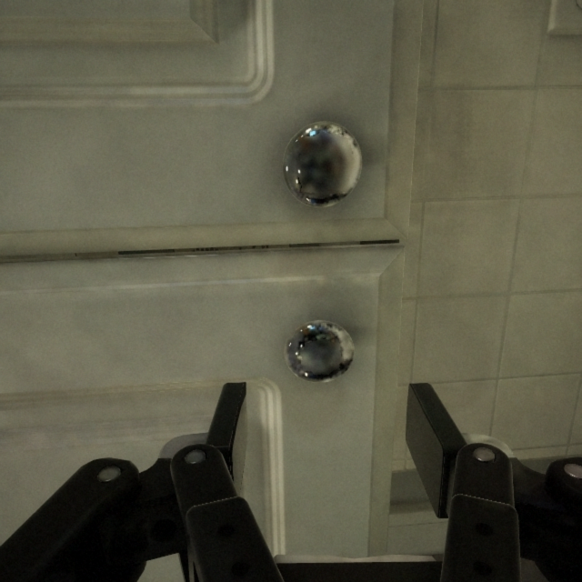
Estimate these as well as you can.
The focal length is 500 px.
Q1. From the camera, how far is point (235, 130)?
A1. ~0.195 metres.

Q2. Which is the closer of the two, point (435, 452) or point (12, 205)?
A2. Point (435, 452).

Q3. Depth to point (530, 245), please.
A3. ~0.557 metres.

